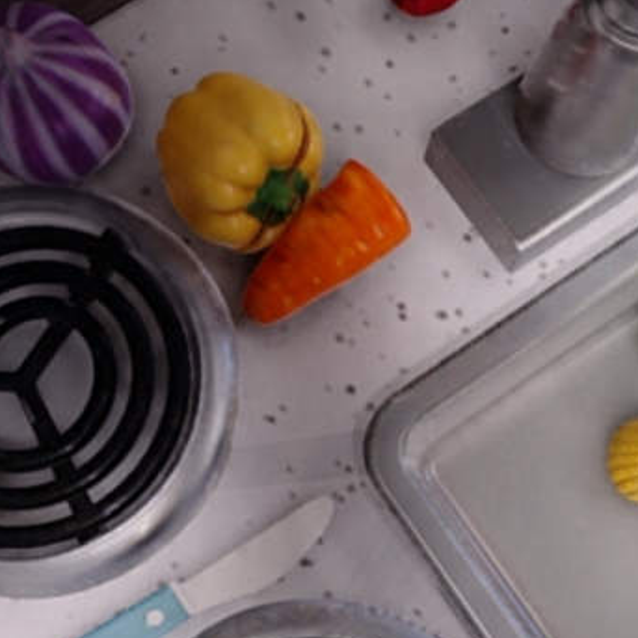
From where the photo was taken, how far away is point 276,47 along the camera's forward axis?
287mm

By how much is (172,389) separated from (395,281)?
0.275 ft

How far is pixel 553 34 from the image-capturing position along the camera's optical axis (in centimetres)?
22.3

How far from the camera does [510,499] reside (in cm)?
30.2

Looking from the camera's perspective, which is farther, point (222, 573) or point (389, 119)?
point (389, 119)

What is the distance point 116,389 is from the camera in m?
0.235

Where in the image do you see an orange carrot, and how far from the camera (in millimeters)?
(272, 292), 239 millimeters

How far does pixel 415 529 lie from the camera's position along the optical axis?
0.233 metres

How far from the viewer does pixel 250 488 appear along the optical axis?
24.0cm

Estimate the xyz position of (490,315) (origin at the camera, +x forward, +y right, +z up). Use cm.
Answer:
(25.6, 5.8, 0.1)

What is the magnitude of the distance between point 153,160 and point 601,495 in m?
0.218

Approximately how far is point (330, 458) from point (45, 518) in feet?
0.303

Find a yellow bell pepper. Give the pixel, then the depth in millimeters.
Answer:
(242,144), 221 millimeters

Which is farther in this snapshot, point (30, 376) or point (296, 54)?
point (296, 54)

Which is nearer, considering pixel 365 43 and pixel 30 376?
pixel 30 376

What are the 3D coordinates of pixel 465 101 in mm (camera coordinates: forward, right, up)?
(279, 52, 76)

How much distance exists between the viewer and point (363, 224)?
235mm

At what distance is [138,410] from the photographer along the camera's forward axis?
23.0cm

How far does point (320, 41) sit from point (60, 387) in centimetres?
15.3
